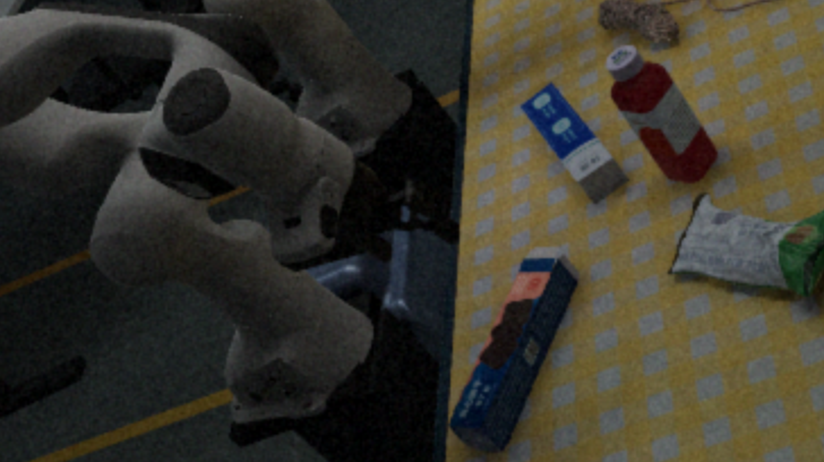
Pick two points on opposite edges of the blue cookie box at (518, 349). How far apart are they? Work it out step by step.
Real size ≈ 6.7 cm
Edges: (489, 336), (543, 360)
Size in the image = √((543 − 489)² + (360 − 336)²) = 59 px
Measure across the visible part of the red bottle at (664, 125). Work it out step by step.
Real size ≈ 7.1 cm
Edges: (640, 142), (691, 108)
Size in the image = √((691 − 640)² + (142 − 108)²) = 61 px
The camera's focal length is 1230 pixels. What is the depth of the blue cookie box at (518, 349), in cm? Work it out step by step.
Distance from the camera = focal length × real size ÷ size in the image = 1230 × 6.7 ÷ 59 = 139.7 cm
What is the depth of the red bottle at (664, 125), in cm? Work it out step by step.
Distance from the camera = focal length × real size ÷ size in the image = 1230 × 7.1 ÷ 61 = 143.2 cm
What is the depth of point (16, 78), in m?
1.21
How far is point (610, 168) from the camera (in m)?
1.54
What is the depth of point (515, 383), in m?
1.37
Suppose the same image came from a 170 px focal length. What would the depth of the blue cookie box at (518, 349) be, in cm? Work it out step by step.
Distance from the camera = focal length × real size ÷ size in the image = 170 × 6.7 ÷ 59 = 19.3 cm
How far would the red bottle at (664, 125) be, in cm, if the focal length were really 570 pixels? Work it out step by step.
Distance from the camera = focal length × real size ÷ size in the image = 570 × 7.1 ÷ 61 = 66.3 cm
